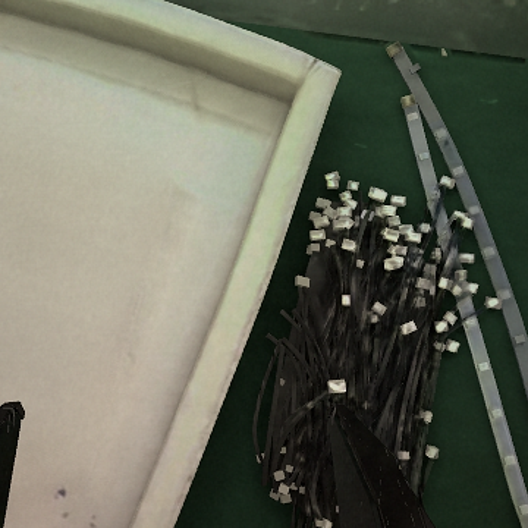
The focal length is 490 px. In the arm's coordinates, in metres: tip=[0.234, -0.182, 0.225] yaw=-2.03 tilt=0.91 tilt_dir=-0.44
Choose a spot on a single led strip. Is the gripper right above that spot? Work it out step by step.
Single led strip: at (518, 338)
Where the gripper would land: (199, 376)
Error right in the image ≈ 0.194 m
Error up in the image ≈ 0.022 m
Image right, in the arm's axes = (cos(yaw), sin(yaw)) = (cos(-2.03), sin(-2.03)) = (-0.443, -0.896)
Image up, in the arm's axes = (-sin(yaw), cos(yaw)) = (0.896, -0.443)
Move = error right · image right + error up · image up = 0.194 · (-0.443, -0.896) + 0.022 · (0.896, -0.443) = (-0.066, -0.184) m
Goal = tip + move = (0.234, -0.182) + (-0.066, -0.184) = (0.168, -0.366) m
Length of the move = √((-0.066)² + (-0.184)²) = 0.195 m
Lined up (within 0.02 m)? 0.195 ≥ 0.02, so no
